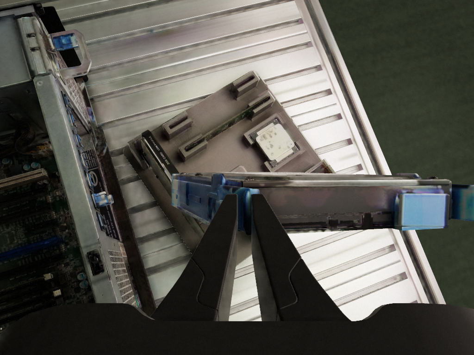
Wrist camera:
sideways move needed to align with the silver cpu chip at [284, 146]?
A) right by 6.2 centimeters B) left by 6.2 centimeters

A) right by 6.2 centimeters

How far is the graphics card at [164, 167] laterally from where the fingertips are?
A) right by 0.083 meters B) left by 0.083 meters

B) left by 0.083 meters

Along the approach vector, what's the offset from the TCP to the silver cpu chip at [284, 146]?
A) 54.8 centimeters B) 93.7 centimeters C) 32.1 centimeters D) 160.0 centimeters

C) 32.1 centimeters

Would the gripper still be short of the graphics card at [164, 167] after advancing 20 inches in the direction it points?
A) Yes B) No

B) No

